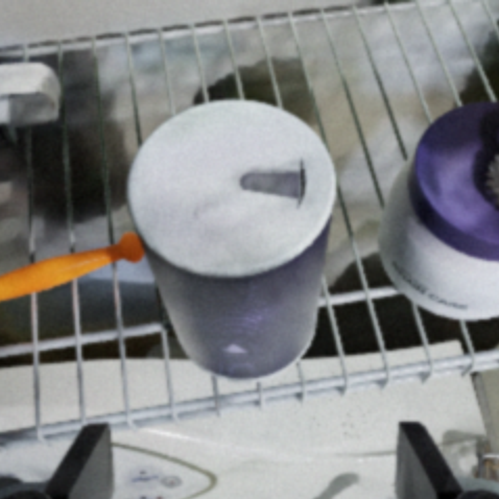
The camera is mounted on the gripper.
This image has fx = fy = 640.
Compared to 2.5 inches, is the canister wider? Return a boolean.
true
Which one's nearer, the white jar at (422, 282) or the canister?
the canister
Work out how far the white jar at (422, 282) is from the canister at (201, 216).
~6.2 inches
